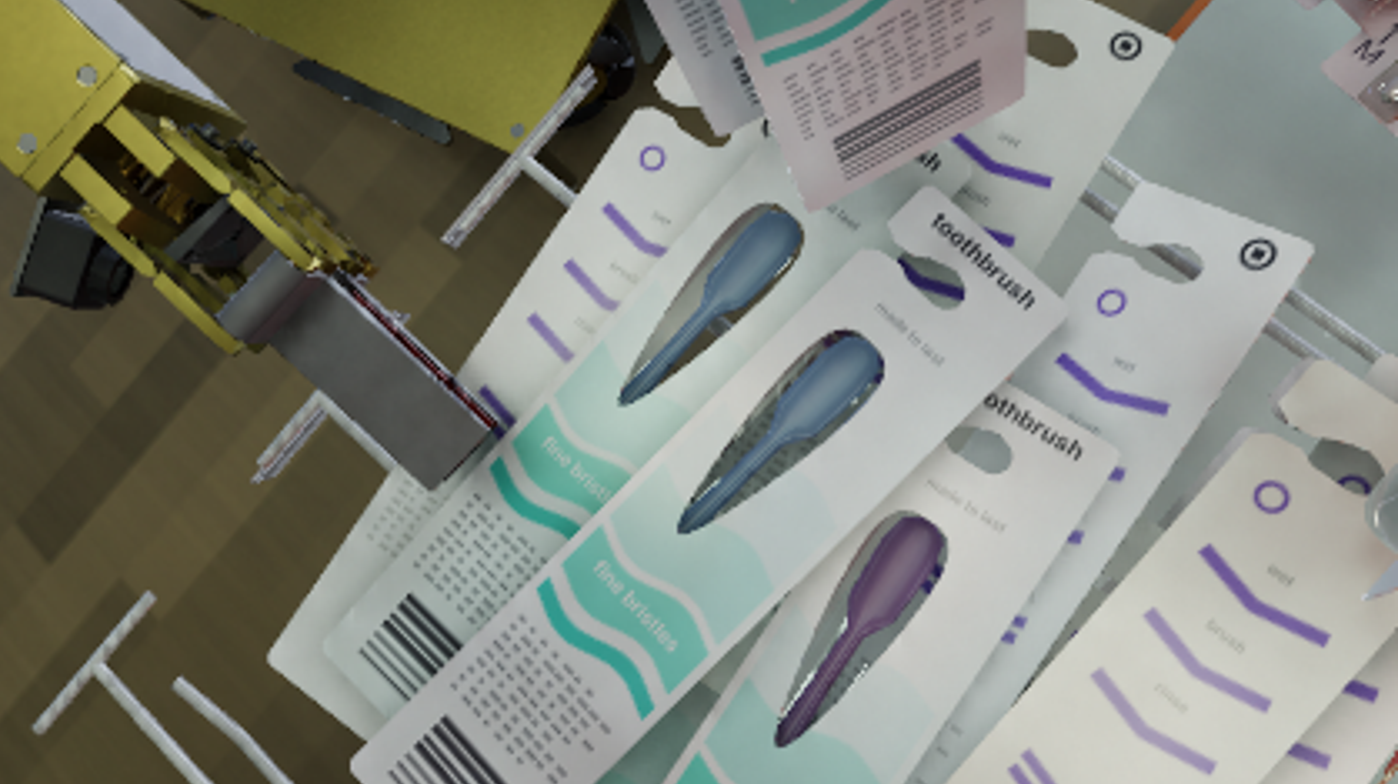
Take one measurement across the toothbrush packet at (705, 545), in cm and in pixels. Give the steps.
True span: about 5.2 cm
Edges: (634, 474), (770, 610)
Span in the image = sqrt((770 - 634)^2 + (610 - 474)^2) = 192 px
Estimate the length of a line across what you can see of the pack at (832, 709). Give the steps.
True span: about 5.1 cm
Edges: (749, 654), (913, 763)
Span in the image = sqrt((913 - 749)^2 + (763 - 654)^2) = 197 px
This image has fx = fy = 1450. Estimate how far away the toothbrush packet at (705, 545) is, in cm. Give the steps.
Depth = focal length * true span / span in the image = 1450 * 5.2 / 192 = 39.3 cm
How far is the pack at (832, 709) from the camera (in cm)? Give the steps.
Depth = focal length * true span / span in the image = 1450 * 5.1 / 197 = 37.5 cm
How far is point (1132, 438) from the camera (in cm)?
38.7
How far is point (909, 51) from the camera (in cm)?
26.9
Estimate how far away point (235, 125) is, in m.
0.44
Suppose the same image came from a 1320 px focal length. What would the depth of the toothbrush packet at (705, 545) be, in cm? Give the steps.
Depth = focal length * true span / span in the image = 1320 * 5.2 / 192 = 35.8 cm
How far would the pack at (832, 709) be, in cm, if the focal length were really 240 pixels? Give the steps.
Depth = focal length * true span / span in the image = 240 * 5.1 / 197 = 6.2 cm
